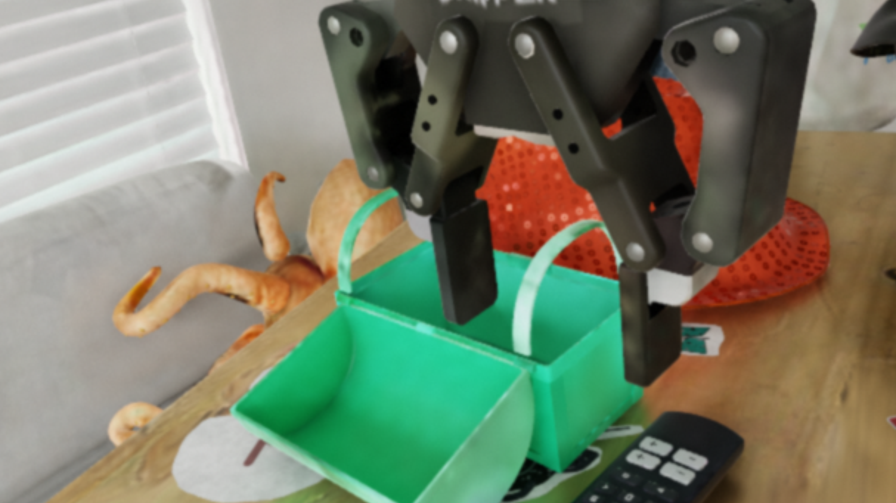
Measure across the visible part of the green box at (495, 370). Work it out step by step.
Physical span ~ 14.5 cm
Endpoints: (338, 270), (599, 436)
Span in pixels = sqrt((599 - 338)**2 + (436 - 270)**2) = 309 px
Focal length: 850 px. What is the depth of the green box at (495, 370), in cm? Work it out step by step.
Distance = focal length * physical span / span in pixels = 850 * 14.5 / 309 = 39.9 cm
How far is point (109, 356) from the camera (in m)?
1.320
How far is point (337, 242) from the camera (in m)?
1.336
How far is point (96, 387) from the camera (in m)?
1.304
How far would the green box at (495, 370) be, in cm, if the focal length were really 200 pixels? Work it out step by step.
Distance = focal length * physical span / span in pixels = 200 * 14.5 / 309 = 9.4 cm
